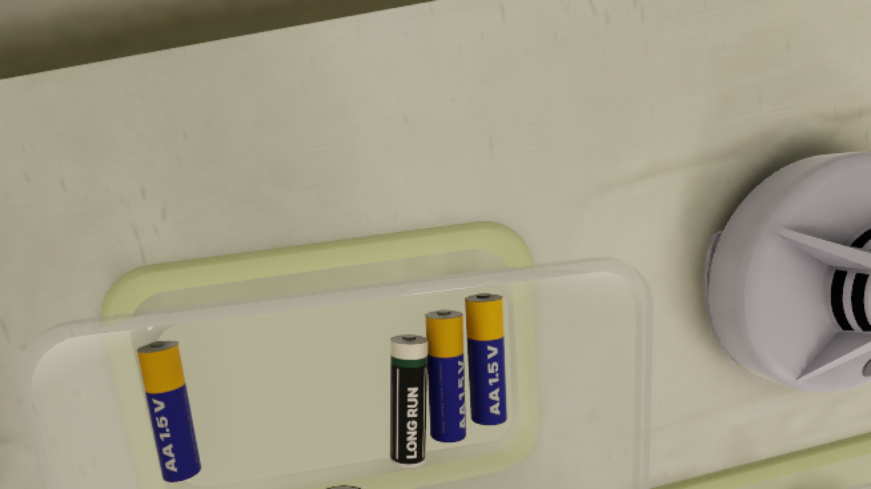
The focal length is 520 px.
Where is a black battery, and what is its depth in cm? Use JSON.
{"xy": [406, 392], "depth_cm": 19.1}
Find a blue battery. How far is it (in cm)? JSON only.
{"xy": [171, 441], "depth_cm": 18.2}
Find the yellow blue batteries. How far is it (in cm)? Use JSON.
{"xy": [444, 384], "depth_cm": 19.2}
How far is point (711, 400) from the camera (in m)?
0.232
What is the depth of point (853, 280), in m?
0.184
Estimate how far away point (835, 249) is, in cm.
18.4
